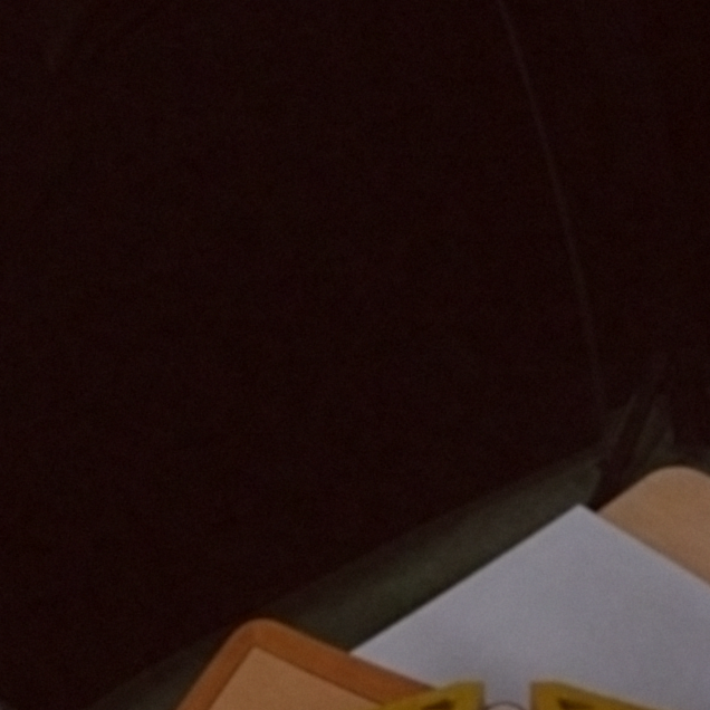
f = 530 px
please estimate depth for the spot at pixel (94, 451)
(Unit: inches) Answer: About 35.5 in.
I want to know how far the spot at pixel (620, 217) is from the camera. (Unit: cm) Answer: That's 107.4 cm.
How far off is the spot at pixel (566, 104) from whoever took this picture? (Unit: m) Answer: About 1.002 m from the camera.
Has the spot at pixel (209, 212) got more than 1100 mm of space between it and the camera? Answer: No
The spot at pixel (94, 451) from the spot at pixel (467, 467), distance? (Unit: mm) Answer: They're about 754 mm apart.
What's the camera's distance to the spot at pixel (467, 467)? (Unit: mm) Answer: 1098 mm.
